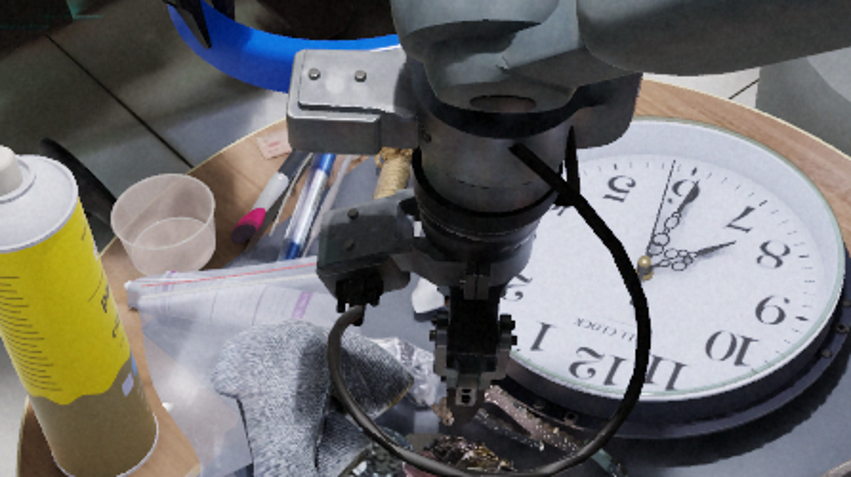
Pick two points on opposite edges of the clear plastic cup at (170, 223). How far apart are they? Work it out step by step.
True size: about 6.8 cm
Edge pixels: (112, 229), (213, 219)
Size in pixels = sqrt((213 - 112)^2 + (229 - 219)^2) = 101 px
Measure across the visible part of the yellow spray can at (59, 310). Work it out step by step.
True size: about 6.2 cm
Edge pixels: (2, 337), (110, 288)
Size in pixels = sqrt((110 - 2)^2 + (337 - 288)^2) = 119 px
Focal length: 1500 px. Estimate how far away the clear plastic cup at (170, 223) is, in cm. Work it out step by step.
Distance from the camera = focal length * true size / size in pixels = 1500 * 6.8 / 101 = 101.0 cm
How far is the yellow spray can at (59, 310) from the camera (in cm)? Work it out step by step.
Distance from the camera = focal length * true size / size in pixels = 1500 * 6.2 / 119 = 78.2 cm
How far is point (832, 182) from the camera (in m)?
0.955
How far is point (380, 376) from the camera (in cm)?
83.4
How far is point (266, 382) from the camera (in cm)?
79.5
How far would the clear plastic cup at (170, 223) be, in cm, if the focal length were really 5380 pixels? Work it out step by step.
Distance from the camera = focal length * true size / size in pixels = 5380 * 6.8 / 101 = 362.2 cm
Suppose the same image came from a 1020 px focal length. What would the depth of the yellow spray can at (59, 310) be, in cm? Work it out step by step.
Distance from the camera = focal length * true size / size in pixels = 1020 * 6.2 / 119 = 53.1 cm
